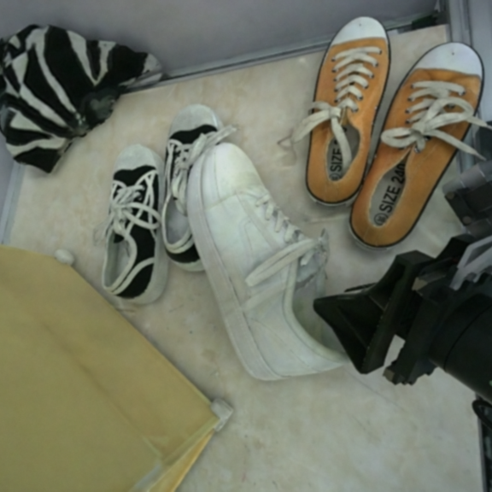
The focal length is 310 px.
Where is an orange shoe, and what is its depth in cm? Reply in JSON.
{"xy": [433, 131], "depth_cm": 30.4}
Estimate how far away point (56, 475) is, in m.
0.180
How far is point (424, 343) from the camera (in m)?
0.194
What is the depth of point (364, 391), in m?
0.331
